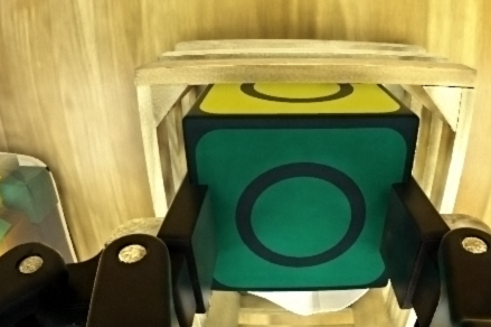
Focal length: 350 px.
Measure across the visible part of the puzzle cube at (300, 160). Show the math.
Real size ≈ 5.9 cm
Edges: (300, 82), (300, 290)
Apparent size = 290 - 82 = 208 px
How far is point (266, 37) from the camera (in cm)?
15.5
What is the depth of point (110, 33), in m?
0.154
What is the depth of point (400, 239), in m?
0.073
